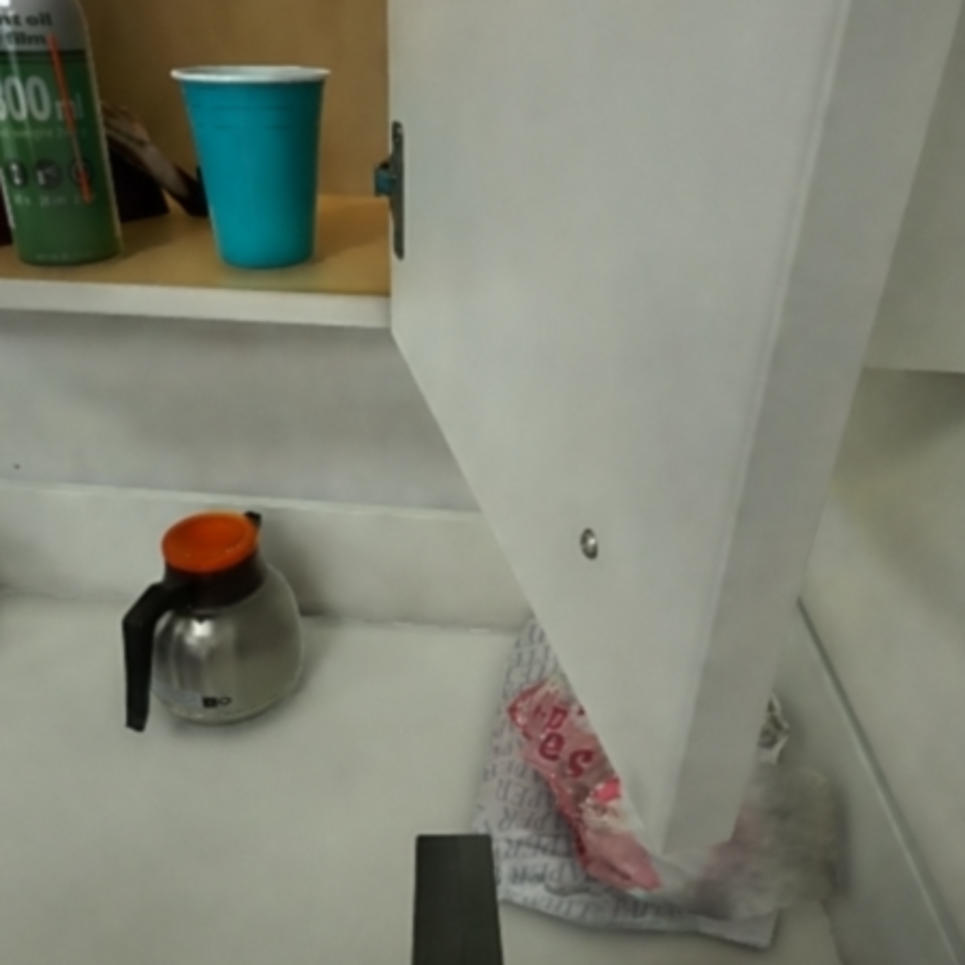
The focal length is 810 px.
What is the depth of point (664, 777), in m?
0.179
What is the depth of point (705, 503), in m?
0.152
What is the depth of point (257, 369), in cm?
84.7
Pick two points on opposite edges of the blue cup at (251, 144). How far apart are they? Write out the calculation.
Physical size ≈ 13.8 cm
Opposite edges: (251, 66), (251, 269)
Apparent size = 269 - 66 = 203 px
